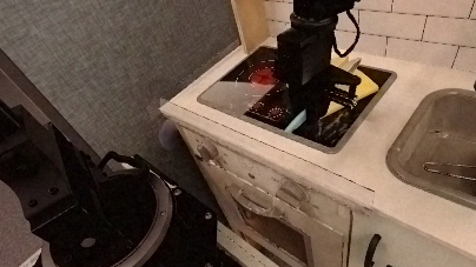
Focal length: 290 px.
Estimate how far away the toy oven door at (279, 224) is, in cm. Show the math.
Real size: about 34.5 cm
Edges: (202, 171), (341, 266)
Apparent size = sqrt((341 - 202)^2 + (266 - 171)^2) = 168 px
Depth = focal length * real size / apparent size = 290 * 34.5 / 168 = 59.6 cm
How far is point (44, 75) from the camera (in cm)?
44.5
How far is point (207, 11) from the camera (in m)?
0.62
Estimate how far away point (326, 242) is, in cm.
47.5
